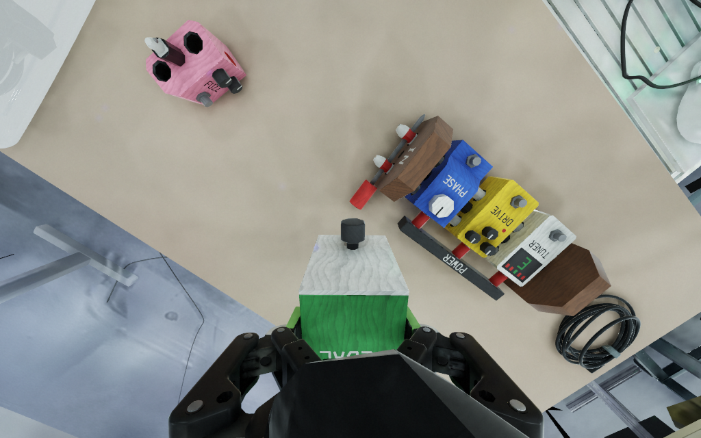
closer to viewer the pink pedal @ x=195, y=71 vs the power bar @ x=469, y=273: The pink pedal
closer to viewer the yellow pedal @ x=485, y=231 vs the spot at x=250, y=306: The yellow pedal @ x=485, y=231
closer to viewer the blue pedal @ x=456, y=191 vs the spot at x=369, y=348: The spot at x=369, y=348
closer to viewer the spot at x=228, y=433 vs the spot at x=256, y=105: The spot at x=228, y=433
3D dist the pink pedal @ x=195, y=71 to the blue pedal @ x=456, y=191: 0.324 m
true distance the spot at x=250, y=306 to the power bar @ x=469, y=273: 0.359 m
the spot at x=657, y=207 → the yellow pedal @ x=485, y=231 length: 0.303 m
